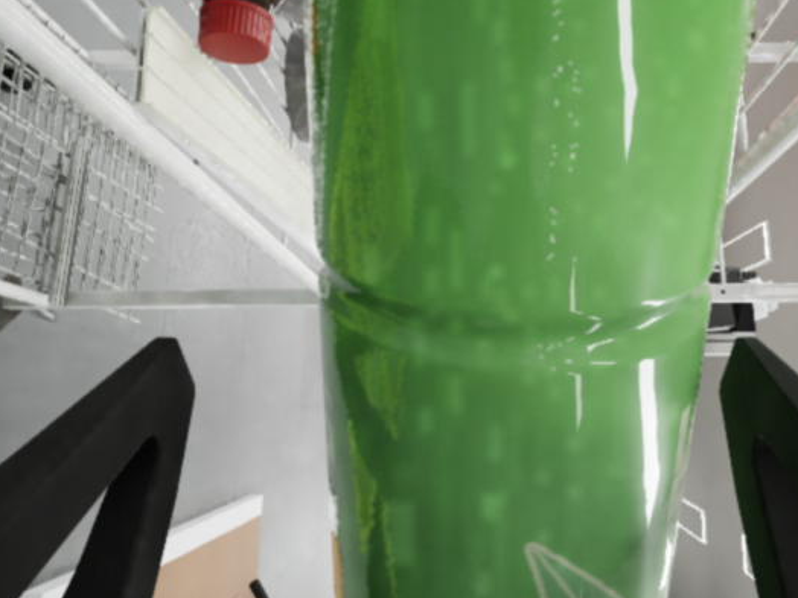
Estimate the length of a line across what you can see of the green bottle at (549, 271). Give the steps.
Actual size ≈ 5.0 cm
Endpoints: (320, 271), (712, 271)
Size in the image = 712 − 320 = 392 px
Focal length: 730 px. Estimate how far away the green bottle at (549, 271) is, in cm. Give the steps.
Distance = focal length × actual size ÷ size in the image = 730 × 5.0 ÷ 392 = 9.3 cm
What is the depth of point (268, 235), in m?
0.462
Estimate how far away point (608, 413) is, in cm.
8.8
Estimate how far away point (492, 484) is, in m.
0.089
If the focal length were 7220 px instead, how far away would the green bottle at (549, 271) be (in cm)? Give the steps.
Distance = focal length × actual size ÷ size in the image = 7220 × 5.0 ÷ 392 = 92.1 cm
